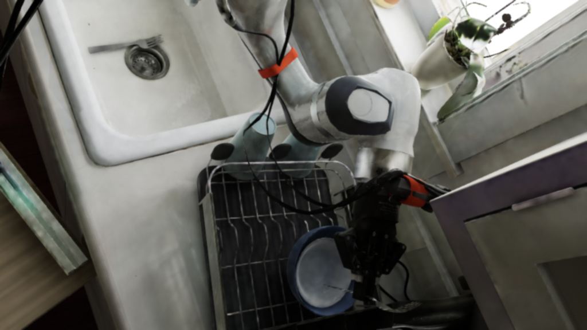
Q: Can you tell how far the metal utensil seen at (110, 47) is from the camera?
(A) 1.138 m
(B) 0.605 m
A: A
Q: Estimate the camera's range to the potted orchid seen at (457, 60).
(A) 0.842 m
(B) 1.445 m
A: A
Q: the surface at (394, 88) or the dish rack seen at (212, 237) nearer to camera
(A) the dish rack seen at (212, 237)
(B) the surface at (394, 88)
A: B
